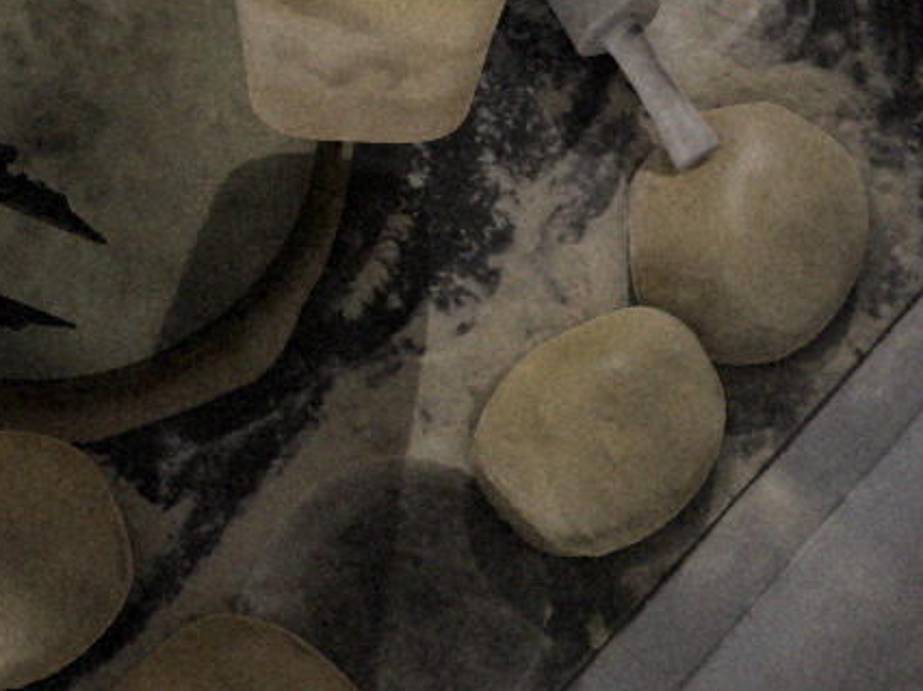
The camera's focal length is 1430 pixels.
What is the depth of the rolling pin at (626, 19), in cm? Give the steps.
Actual span ≈ 6.7 cm
Edges: (576, 49), (659, 0)
Span in pixels = √((659 - 576)² + (49 - 0)²) = 96 px
Depth = focal length · actual span / span in pixels = 1430 · 6.7 / 96 = 99.8 cm
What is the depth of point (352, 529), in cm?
92.8
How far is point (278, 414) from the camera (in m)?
0.952
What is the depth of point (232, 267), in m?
0.978
